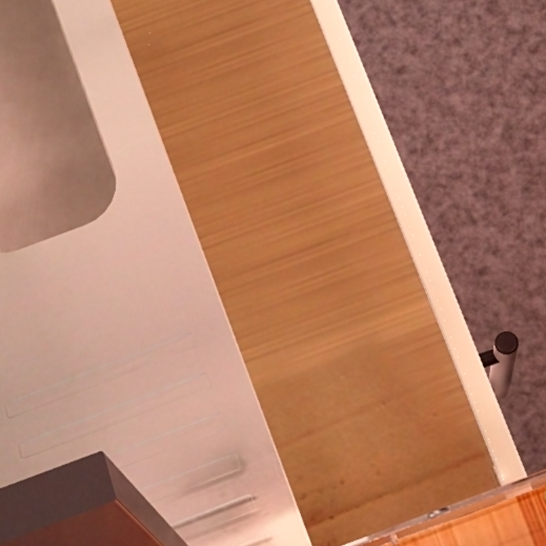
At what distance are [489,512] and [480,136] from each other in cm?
69.3

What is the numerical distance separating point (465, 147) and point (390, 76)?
76 mm

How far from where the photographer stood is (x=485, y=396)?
1067mm

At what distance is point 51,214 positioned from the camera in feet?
3.55

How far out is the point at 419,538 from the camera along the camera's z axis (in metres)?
0.94

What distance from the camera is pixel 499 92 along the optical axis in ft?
5.27

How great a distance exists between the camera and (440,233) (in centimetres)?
158.4

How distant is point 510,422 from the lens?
1550 millimetres

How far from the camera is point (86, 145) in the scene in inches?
42.85

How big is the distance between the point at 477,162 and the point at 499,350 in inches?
19.36

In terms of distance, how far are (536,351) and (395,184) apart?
0.49 m

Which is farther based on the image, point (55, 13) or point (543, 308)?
point (543, 308)

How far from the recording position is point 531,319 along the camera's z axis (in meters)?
1.57

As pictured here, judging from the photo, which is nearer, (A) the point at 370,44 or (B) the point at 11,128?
(B) the point at 11,128

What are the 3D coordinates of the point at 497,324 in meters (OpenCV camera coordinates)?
(0.157, 0.036, 1.567)

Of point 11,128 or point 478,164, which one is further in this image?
point 478,164

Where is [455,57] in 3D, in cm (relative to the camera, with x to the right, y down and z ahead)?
(13.1, -15.6, 161.4)
